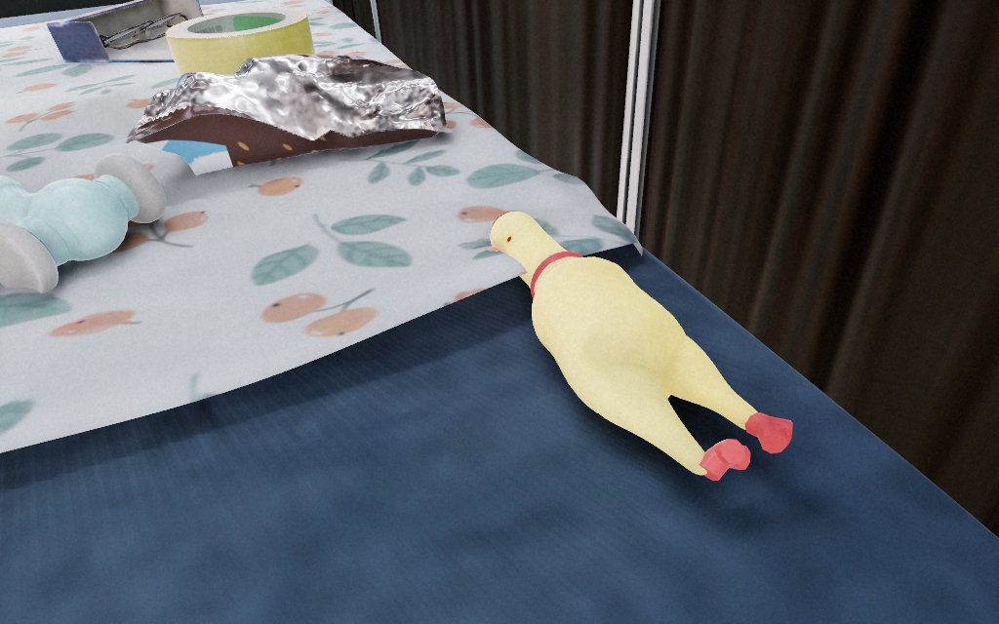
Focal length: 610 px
1. How far is the yellow rubber chicken located at (609, 374) located from the eyeglasses located at (147, 33) (cm)?
71.8
2. will need to grip the brown snack bag, how wide is it
(in cm)
5.6
3. Actual length of the brown snack bag, please. (in cm)
16.4
